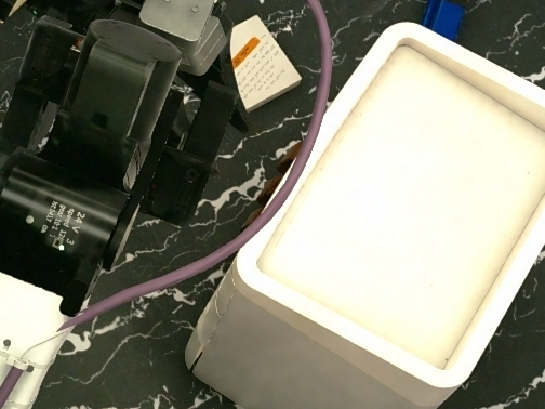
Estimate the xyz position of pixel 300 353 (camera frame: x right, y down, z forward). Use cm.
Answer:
(2.2, 11.6, 141.5)

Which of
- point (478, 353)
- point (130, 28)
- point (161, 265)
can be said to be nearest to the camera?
point (130, 28)

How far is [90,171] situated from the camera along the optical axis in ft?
3.514

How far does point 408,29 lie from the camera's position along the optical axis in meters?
1.467

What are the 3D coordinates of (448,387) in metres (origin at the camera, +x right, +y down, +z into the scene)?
(0.130, 0.135, 1.332)

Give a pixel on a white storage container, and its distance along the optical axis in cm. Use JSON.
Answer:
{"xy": [494, 153], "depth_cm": 145.5}

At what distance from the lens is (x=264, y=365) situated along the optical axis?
1477 mm

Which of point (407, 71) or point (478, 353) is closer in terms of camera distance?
point (478, 353)

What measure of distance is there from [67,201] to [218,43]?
371mm

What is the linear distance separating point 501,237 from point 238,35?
397 millimetres

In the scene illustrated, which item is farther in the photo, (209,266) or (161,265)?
(161,265)

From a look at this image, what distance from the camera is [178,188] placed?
4.013ft

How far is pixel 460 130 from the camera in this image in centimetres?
145.6

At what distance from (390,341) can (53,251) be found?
1.382 ft

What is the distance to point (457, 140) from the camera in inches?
57.19

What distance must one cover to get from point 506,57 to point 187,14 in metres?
0.668

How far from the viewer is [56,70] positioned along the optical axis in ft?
3.941

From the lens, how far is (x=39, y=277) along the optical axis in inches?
40.38
